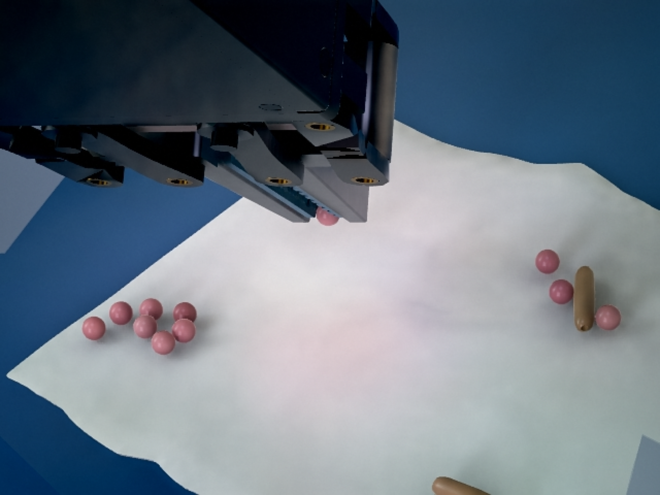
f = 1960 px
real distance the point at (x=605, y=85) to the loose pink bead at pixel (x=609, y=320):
4.5 inches
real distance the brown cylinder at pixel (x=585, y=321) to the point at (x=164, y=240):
5.3 inches
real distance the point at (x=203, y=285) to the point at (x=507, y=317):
3.4 inches
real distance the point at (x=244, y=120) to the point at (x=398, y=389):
4.8 inches
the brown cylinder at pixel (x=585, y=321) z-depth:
18.7 inches
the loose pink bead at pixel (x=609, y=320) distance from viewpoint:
18.7 inches
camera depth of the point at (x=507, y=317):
19.3 inches
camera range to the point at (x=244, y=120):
14.8 inches
